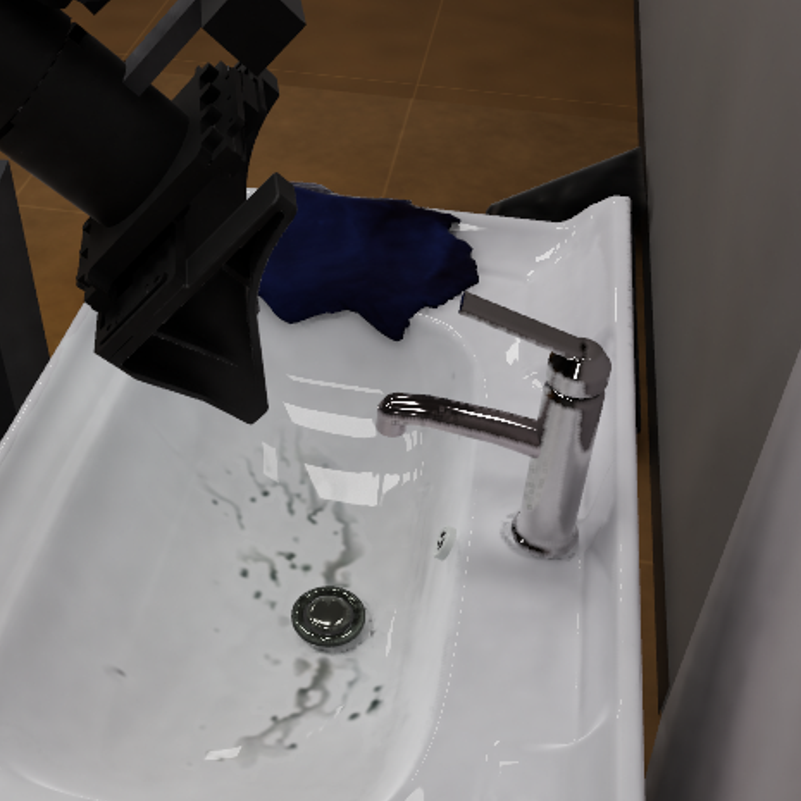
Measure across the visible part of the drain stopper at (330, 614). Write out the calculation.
True size ~ 3.4 cm
Opposite edges: (307, 614), (351, 614)
Apparent size = 351 - 307 = 44 px
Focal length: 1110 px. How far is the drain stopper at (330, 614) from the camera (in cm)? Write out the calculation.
Depth = focal length * true size / apparent size = 1110 * 3.4 / 44 = 85.8 cm
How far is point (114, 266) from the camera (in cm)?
44.2
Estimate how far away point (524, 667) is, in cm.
69.5
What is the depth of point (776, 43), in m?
1.393
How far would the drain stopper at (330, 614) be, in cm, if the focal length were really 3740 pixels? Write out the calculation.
Depth = focal length * true size / apparent size = 3740 * 3.4 / 44 = 289.0 cm
